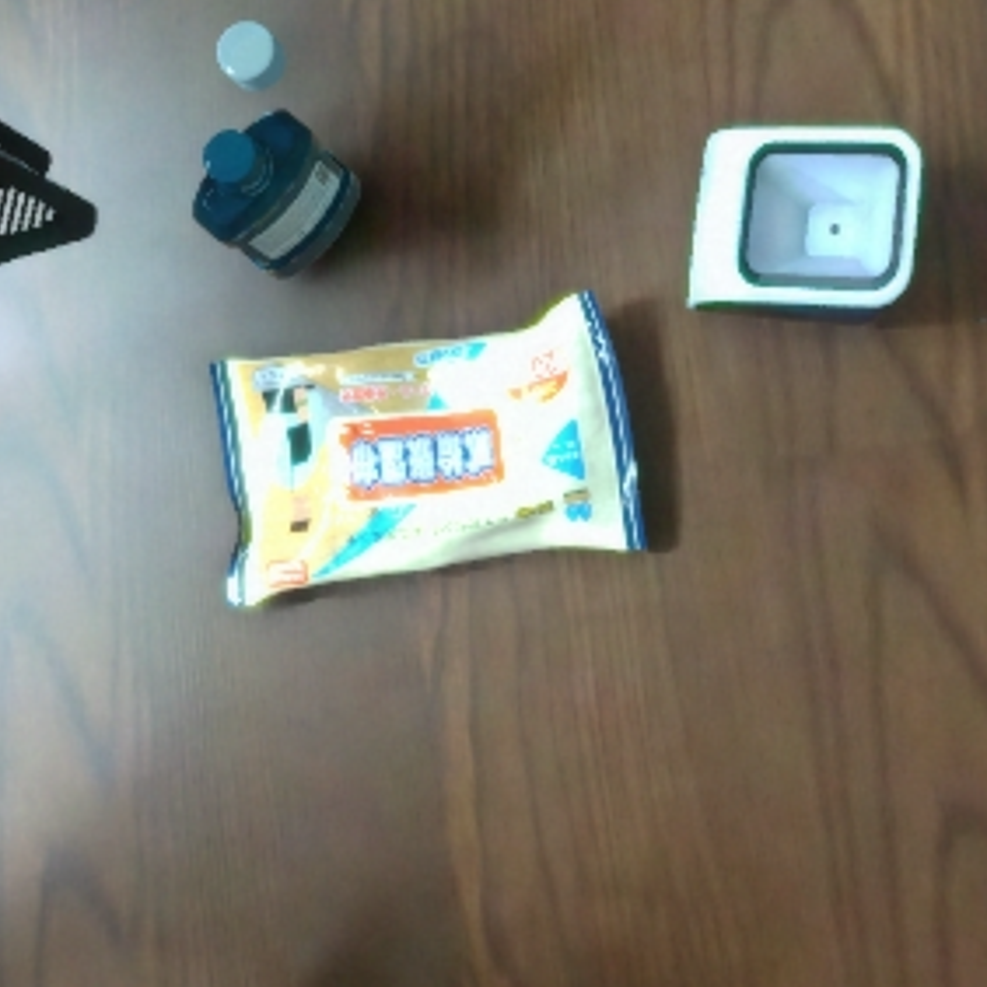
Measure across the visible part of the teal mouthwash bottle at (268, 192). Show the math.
Actual size: about 6.8 cm
Edge pixels: (220, 241), (318, 143)
Size in pixels = sqrt((318 - 220)^2 + (241 - 143)^2) = 139 px
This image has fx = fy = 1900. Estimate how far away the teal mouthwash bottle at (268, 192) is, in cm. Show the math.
Depth = focal length * actual size / size in pixels = 1900 * 6.8 / 139 = 92.9 cm
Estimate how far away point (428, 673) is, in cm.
100.3
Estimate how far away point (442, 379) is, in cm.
99.6
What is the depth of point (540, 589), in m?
0.998
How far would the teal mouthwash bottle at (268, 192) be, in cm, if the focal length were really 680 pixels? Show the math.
Depth = focal length * actual size / size in pixels = 680 * 6.8 / 139 = 33.3 cm
